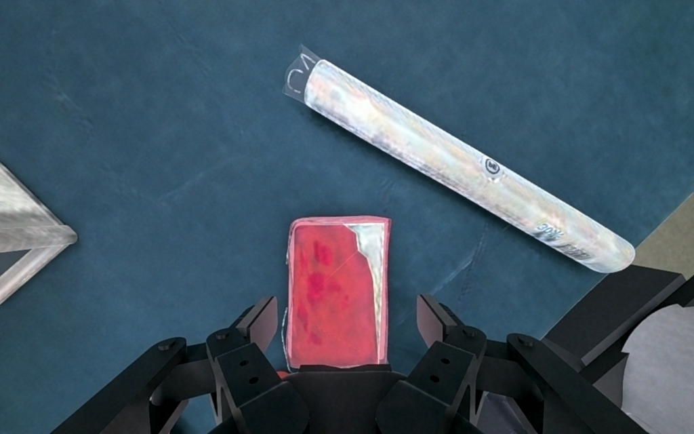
which farther the white long roll at x=396, y=119 vs the surface at x=599, y=207:
the surface at x=599, y=207
the surface at x=623, y=429 camera depth:
5.3 centimeters
measured depth of the surface at x=426, y=194:
21.0 centimeters
camera depth of the surface at x=465, y=266:
21.6 centimeters
the surface at x=484, y=382 vs the surface at x=471, y=24 closest:
the surface at x=484, y=382
the surface at x=528, y=32 camera range:
21.2 centimeters
Euclidean the surface at x=484, y=382–the white long roll at x=396, y=119:
15.9 centimeters
